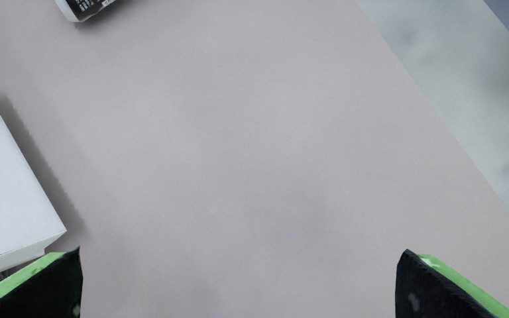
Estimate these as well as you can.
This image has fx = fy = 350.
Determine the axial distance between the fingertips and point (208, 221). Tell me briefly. 14.5 centimeters along the approach axis.
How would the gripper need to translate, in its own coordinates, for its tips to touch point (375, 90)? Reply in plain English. Estimate: 10.0 centimeters to the right, 7.6 centimeters up and 18.1 centimeters forward.
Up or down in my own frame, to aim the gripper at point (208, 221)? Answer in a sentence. In the end effector's frame, pointing straight at point (208, 221) requires the gripper to move down.
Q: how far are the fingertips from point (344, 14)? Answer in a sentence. It's 25.6 centimeters.
